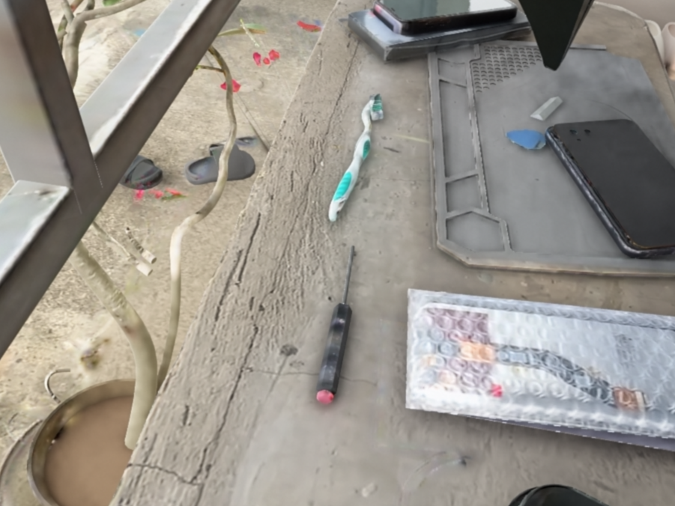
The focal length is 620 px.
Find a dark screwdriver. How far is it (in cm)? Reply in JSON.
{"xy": [338, 323], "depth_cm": 39.6}
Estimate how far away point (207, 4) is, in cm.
39.8
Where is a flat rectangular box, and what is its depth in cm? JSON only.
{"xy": [383, 46], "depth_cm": 63.4}
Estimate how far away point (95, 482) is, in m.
0.993
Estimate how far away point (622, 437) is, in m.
0.339
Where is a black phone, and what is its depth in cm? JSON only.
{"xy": [493, 7], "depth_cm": 67.1}
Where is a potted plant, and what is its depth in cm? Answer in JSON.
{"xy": [88, 437], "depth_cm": 104.6}
